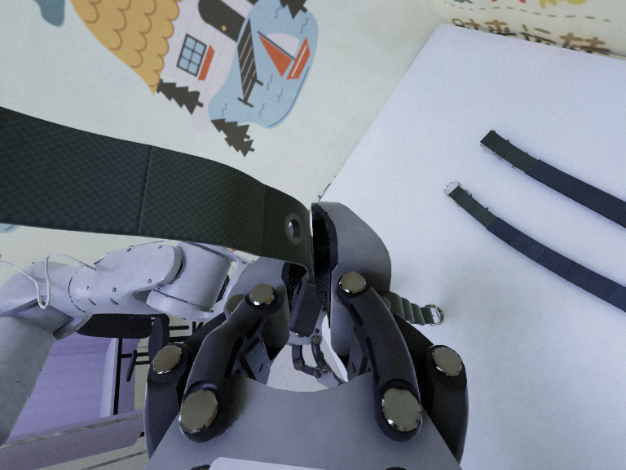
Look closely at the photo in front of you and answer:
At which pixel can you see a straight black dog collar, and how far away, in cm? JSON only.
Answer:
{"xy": [538, 167], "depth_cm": 34.2}

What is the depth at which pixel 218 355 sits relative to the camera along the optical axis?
6.4 cm

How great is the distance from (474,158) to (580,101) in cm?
12.4

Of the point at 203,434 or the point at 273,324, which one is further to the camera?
the point at 273,324

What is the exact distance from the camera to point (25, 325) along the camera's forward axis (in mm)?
386

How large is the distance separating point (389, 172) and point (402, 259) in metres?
0.174

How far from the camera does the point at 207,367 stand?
0.203 ft

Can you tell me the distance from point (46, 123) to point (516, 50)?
547 millimetres

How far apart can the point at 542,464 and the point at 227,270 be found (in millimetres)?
429

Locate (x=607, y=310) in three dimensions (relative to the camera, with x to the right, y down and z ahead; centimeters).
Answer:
(31.0, 7.9, 28.3)

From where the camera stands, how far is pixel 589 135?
0.317 m

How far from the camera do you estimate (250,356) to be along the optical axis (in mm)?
75

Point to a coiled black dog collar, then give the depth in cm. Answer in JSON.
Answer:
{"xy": [244, 211], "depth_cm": 6.2}

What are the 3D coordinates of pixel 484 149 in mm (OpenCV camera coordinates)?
(256, -127, 402)

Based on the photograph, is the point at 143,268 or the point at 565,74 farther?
the point at 565,74

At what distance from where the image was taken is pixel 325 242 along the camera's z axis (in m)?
0.097

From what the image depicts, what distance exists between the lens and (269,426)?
6.0cm

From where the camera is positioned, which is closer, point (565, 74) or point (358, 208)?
point (565, 74)

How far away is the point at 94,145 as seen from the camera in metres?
0.048
